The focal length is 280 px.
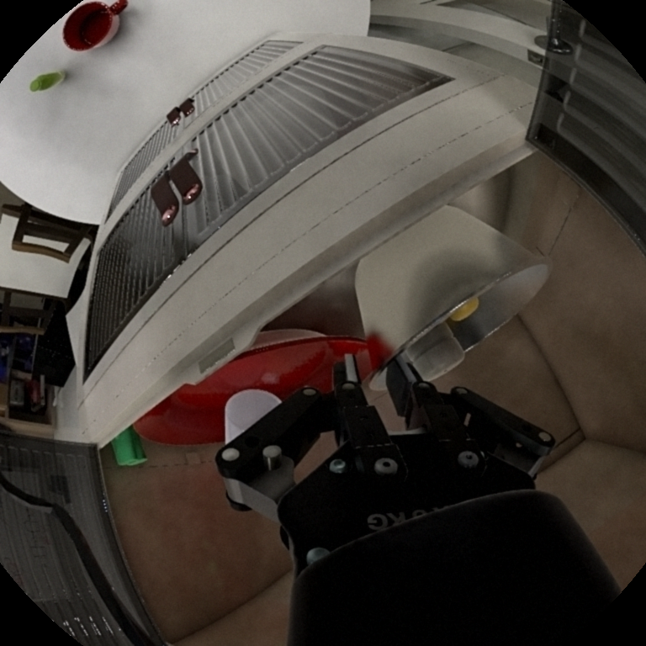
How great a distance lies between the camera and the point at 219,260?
5.39 inches

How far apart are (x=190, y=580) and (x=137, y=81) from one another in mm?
788

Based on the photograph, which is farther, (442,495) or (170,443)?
(170,443)

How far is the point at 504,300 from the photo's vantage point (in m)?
0.200

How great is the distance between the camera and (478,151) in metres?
0.087

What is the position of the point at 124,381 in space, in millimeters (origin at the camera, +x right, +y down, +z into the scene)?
(-138, 41, 156)

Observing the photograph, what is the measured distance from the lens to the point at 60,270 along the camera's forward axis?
860 millimetres

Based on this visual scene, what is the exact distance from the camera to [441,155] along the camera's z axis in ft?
0.309

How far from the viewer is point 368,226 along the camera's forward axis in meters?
0.104

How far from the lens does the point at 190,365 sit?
5.43 inches

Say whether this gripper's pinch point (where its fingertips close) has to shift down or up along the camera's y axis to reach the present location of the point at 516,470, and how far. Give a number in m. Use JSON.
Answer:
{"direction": "down", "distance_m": 0.021}

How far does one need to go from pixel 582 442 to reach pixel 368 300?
340 mm

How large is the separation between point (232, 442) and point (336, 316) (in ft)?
0.563

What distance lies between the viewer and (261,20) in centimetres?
29.4

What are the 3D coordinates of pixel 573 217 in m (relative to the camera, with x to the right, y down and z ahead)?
(0.165, -0.070, 0.120)

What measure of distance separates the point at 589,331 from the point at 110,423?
39.4cm

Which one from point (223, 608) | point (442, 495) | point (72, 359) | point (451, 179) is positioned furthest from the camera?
point (72, 359)

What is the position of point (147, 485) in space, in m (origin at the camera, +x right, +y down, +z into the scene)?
(-0.194, 0.180, 0.226)

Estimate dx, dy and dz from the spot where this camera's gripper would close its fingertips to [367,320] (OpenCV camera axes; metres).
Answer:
(-0.002, -0.032, 0.000)

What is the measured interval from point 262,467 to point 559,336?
0.986ft

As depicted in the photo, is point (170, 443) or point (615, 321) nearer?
point (615, 321)

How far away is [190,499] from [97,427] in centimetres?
16.0

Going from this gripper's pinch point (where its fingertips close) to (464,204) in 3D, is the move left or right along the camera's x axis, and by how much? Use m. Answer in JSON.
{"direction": "right", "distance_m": 0.076}

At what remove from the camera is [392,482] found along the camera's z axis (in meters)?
0.062

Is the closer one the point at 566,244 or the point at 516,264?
the point at 516,264

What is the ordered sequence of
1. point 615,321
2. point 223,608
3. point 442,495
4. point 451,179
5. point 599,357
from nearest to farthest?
point 442,495
point 451,179
point 615,321
point 599,357
point 223,608

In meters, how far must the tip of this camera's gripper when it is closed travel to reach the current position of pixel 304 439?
0.075
